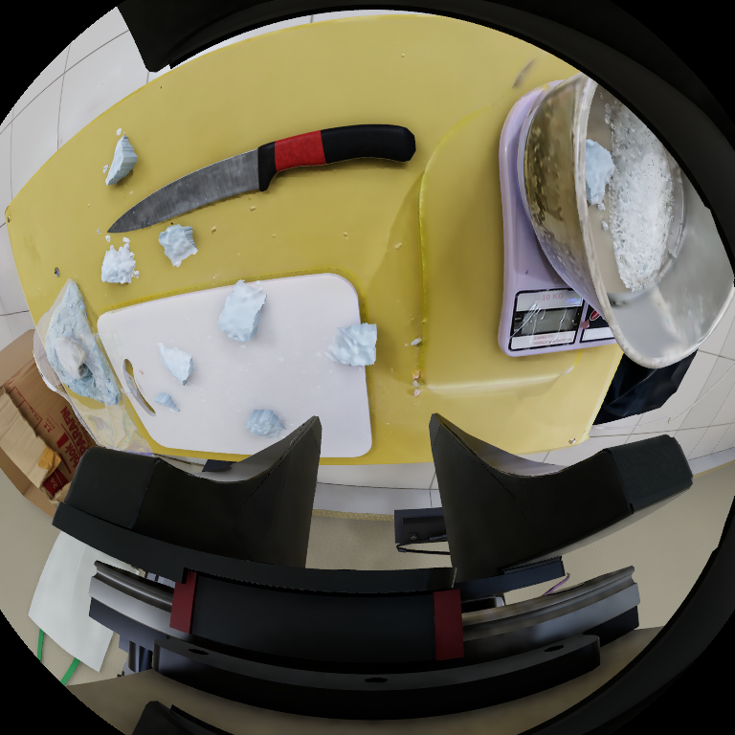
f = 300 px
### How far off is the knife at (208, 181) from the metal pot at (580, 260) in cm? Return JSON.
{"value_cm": 25.9}

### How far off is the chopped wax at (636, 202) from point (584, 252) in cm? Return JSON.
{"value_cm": 10.6}

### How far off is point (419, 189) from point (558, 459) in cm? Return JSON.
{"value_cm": 79.4}

